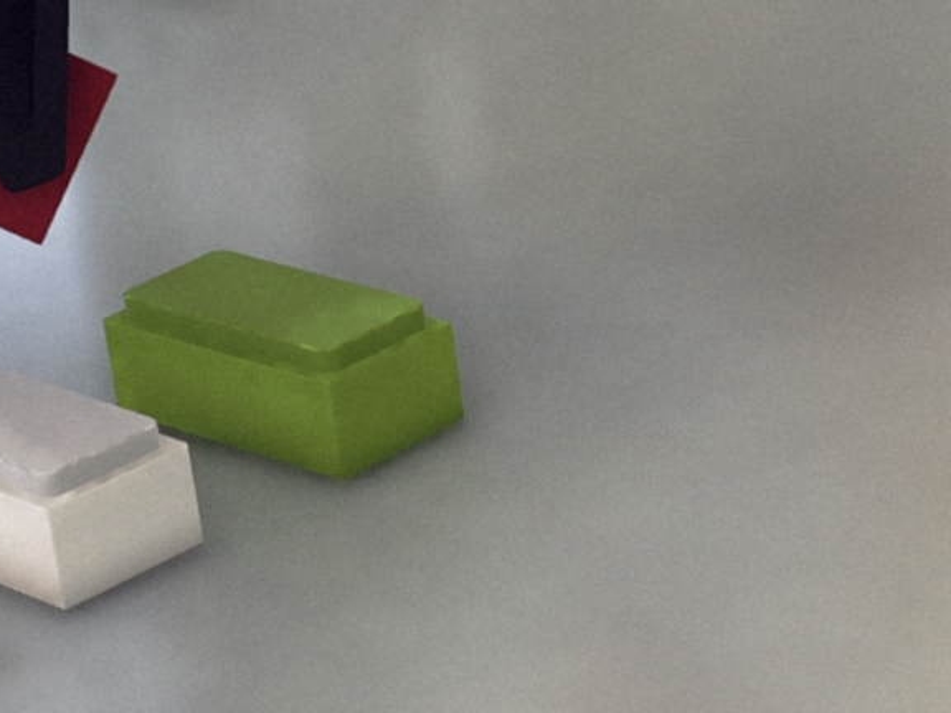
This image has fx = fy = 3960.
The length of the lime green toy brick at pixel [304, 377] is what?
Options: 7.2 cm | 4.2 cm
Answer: 7.2 cm
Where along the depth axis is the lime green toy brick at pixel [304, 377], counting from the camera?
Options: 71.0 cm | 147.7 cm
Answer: 71.0 cm
